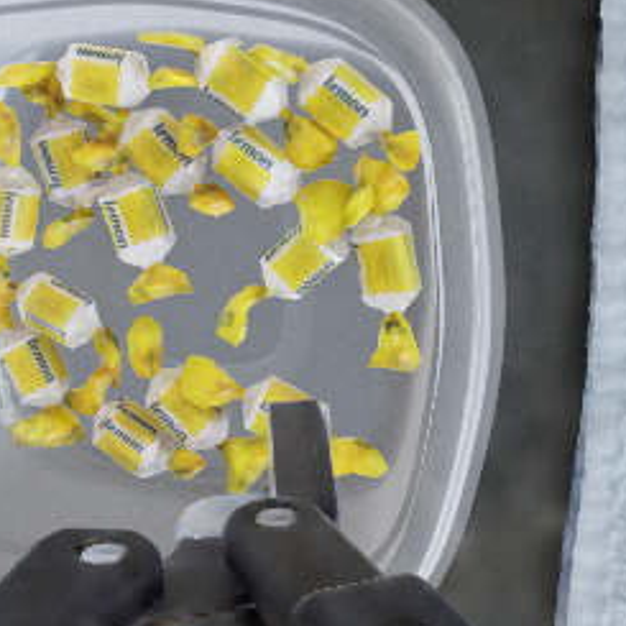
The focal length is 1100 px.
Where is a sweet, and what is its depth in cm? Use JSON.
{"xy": [277, 182], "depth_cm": 28.5}
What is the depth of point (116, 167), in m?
0.30
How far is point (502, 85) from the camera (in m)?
0.28
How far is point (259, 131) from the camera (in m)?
0.29
